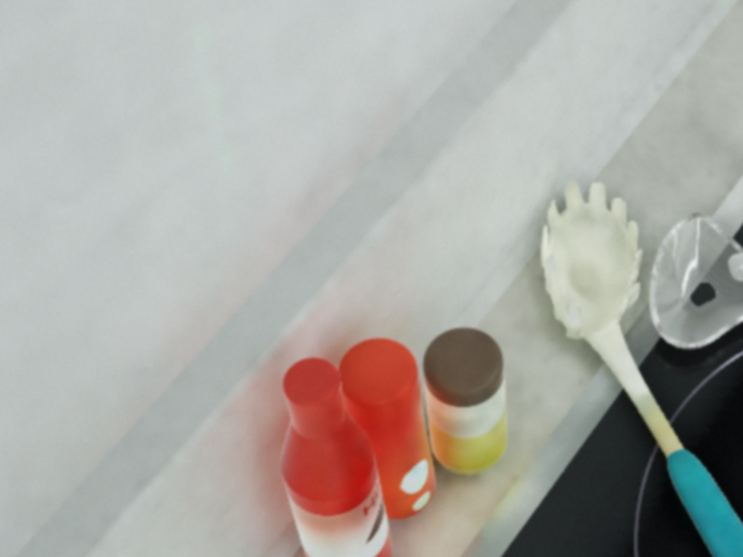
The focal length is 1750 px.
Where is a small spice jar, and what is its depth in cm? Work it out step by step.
Pixel: (457, 353)
Opposite edges: (426, 403), (505, 397)
Apparent size = √((505 − 426)² + (403 − 397)²) = 79 px
True size ≈ 2.5 cm
Depth = focal length × true size / apparent size = 1750 × 2.5 / 79 = 55.4 cm
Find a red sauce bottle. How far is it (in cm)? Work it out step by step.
Pixel: (323, 436)
Opposite edges: (286, 487), (376, 464)
Apparent size = √((376 − 286)² + (487 − 464)²) = 93 px
True size ≈ 2.6 cm
Depth = focal length × true size / apparent size = 1750 × 2.6 / 93 = 48.9 cm
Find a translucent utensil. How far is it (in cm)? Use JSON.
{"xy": [701, 242], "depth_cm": 62.5}
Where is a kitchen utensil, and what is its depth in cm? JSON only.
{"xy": [584, 247], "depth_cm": 62.9}
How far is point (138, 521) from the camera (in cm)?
46.4
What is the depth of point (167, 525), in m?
0.480
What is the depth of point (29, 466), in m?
0.434
